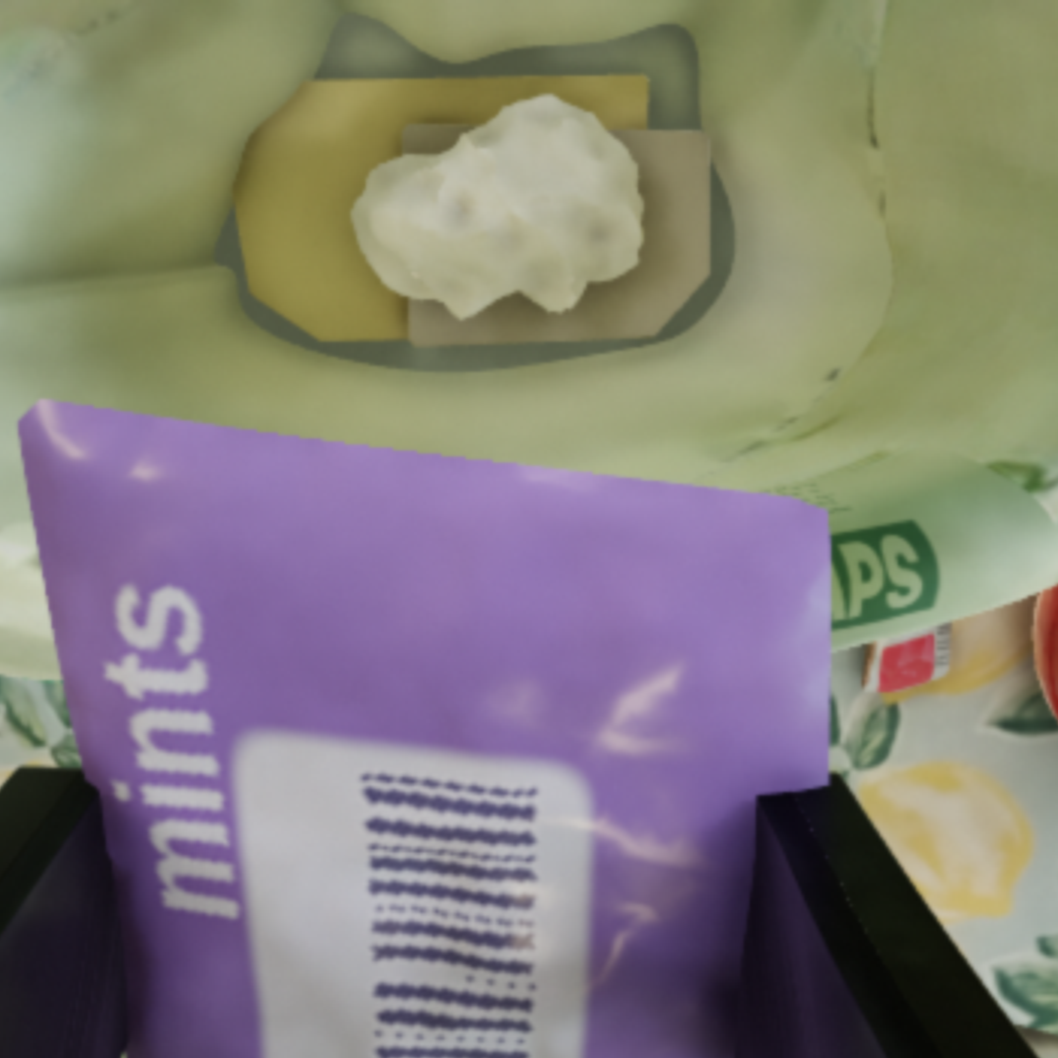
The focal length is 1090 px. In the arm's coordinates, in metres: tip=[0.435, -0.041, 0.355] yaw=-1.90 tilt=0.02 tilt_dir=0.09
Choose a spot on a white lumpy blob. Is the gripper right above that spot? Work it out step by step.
White lumpy blob: at (539, 182)
Where the gripper would land: (472, 400)
Error right in the image ~ 0.019 m
Error up in the image ~ 0.063 m
Image right, in the arm's axes = (cos(yaw), sin(yaw)) = (cos(-1.90), sin(-1.90)) = (-0.323, -0.946)
Image up, in the arm's axes = (-sin(yaw), cos(yaw)) = (0.946, -0.323)
Move = error right * image right + error up * image up = 0.019 * (-0.323, -0.946) + 0.063 * (0.946, -0.323) = (0.053, -0.038) m
Target = tip + move = (0.435, -0.041) + (0.053, -0.038) = (0.488, -0.079) m
Length of the move = sqrt(0.053**2 + (-0.038)**2) = 0.065 m
Lined up (within 0.02 m)? 0.065 >= 0.02, so no
